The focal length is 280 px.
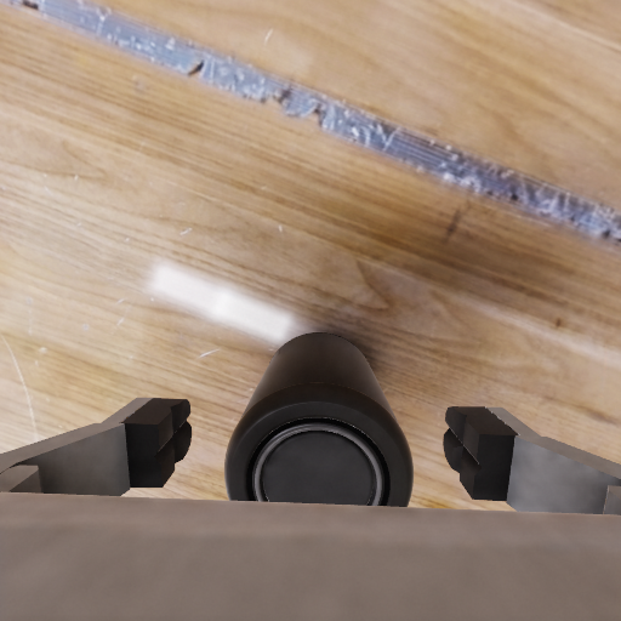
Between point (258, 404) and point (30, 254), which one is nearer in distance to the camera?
point (258, 404)

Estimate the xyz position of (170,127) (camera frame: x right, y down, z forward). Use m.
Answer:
(-0.094, -0.122, 0.189)

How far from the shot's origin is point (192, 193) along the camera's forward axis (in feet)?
0.640

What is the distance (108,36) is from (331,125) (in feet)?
0.507

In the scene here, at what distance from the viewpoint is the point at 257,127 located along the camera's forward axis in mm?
187

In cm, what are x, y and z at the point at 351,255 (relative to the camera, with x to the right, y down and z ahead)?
(2.8, -3.9, 19.8)

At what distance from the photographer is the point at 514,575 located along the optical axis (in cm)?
2.7

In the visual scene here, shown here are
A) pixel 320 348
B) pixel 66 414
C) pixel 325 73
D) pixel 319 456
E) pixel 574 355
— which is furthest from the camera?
pixel 66 414

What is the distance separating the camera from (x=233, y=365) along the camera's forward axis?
213 millimetres

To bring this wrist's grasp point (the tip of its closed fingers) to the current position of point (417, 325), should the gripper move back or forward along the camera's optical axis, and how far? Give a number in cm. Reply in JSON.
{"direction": "forward", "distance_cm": 11.5}

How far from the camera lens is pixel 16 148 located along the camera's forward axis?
0.195m

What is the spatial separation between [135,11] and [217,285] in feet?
0.589

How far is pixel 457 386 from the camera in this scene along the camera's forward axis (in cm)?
20.9

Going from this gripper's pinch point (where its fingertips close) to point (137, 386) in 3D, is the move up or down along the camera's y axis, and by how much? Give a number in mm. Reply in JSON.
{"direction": "down", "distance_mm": 24}

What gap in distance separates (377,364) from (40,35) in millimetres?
315

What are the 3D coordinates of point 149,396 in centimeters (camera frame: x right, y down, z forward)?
(-12.4, 6.6, 21.9)

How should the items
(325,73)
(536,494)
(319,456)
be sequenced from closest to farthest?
(536,494) → (319,456) → (325,73)

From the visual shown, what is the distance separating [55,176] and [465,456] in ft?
0.928

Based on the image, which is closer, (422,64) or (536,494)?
(536,494)

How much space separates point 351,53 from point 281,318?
0.580 feet

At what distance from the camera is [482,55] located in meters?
0.177

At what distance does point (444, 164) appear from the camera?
0.187 m

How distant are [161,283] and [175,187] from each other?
2.66 inches

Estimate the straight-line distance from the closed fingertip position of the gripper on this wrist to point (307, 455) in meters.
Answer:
0.032

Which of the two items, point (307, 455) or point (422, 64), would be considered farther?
point (422, 64)

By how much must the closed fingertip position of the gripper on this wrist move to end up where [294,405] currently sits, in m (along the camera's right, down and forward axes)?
(-0.008, 0.001, 0.018)

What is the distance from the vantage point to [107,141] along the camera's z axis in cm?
19.2
